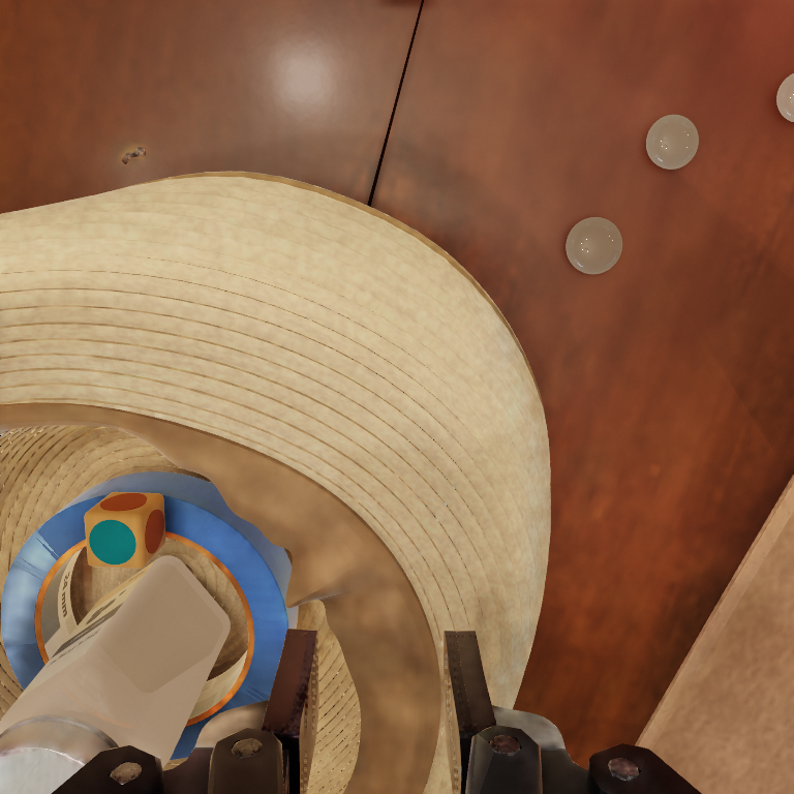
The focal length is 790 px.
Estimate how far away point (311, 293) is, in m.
0.21
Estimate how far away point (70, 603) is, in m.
0.32
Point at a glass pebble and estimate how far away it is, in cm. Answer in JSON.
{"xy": [662, 148], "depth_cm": 28.6}
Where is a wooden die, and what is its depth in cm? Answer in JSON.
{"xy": [125, 538], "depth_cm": 26.1}
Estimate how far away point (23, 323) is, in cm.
20.1
